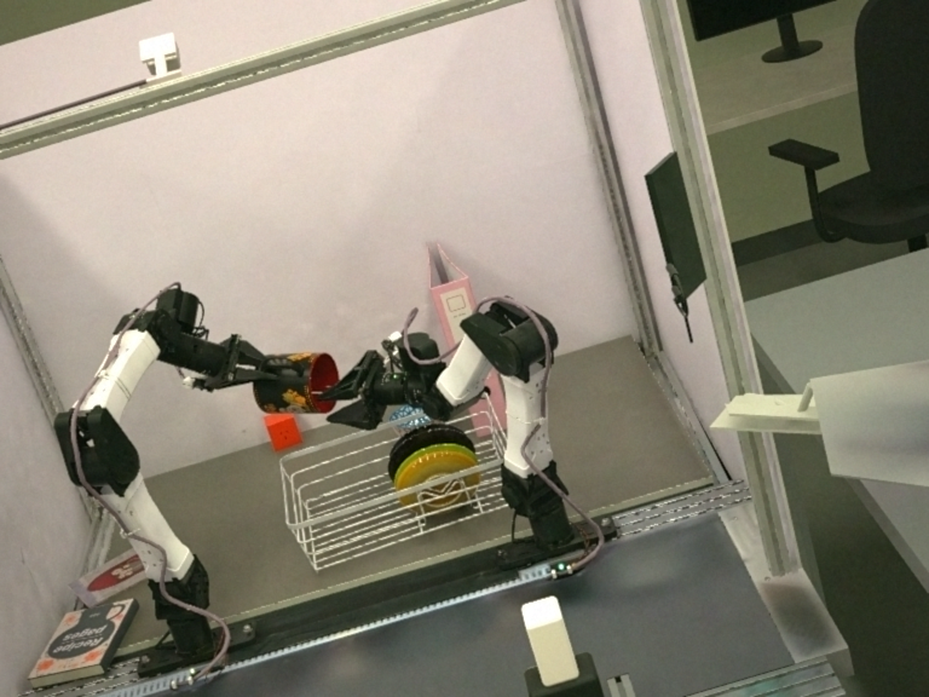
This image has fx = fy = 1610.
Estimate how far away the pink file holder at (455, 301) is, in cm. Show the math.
Physical size ≈ 7.4 cm
Edge pixels: (432, 297), (470, 284)
Size in the image = √((470 − 432)² + (297 − 284)²) = 40 px
Distance = focal length × physical size / size in the image = 1610 × 7.4 / 40 = 297.9 cm
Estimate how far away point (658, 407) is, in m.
2.990
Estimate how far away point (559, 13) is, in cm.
307.6
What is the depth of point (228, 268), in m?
3.230
